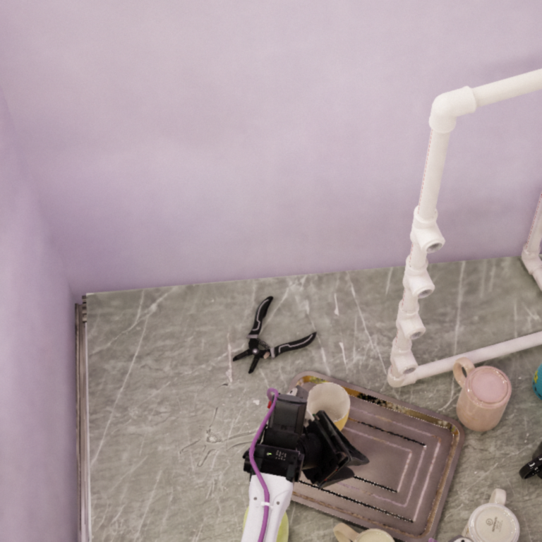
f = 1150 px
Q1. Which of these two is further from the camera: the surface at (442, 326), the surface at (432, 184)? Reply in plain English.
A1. Of the surface at (442, 326) and the surface at (432, 184), the more distant from the viewpoint is the surface at (442, 326).

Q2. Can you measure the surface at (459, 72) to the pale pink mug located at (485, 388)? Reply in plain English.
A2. Measured in 3D, the distance from the surface at (459, 72) to the pale pink mug located at (485, 388) is 60 cm.

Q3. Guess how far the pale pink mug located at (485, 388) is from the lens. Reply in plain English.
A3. Measured from the camera, the pale pink mug located at (485, 388) is 210 cm away.

